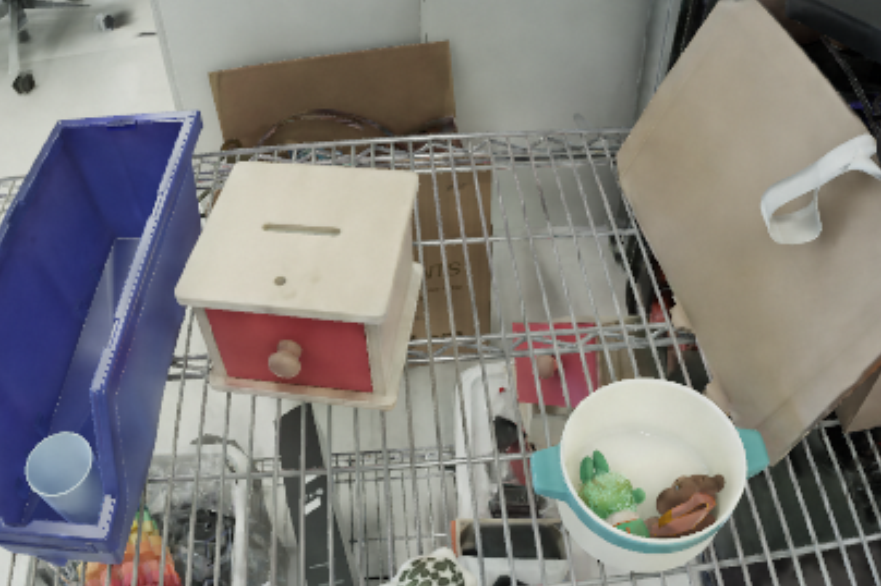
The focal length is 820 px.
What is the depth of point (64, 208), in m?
0.64
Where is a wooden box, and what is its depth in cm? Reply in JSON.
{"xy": [280, 284], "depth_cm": 55.5}
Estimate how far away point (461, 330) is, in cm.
148.5
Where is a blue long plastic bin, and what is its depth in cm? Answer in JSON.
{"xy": [79, 306], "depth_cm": 65.1}
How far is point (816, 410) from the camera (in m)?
0.53
